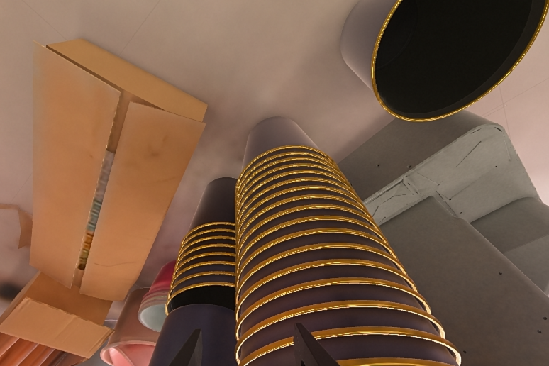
The lateral correction needed for the spot at (335, 260) is to the right.
The side of the gripper that the spot at (356, 249) is on is the right.
In the pointing direction, the distance still to close between the jaws and the spot at (356, 249) is 17 cm.
Measured along the approach axis, the fingertips are short of the spot at (335, 260) by 14 cm.
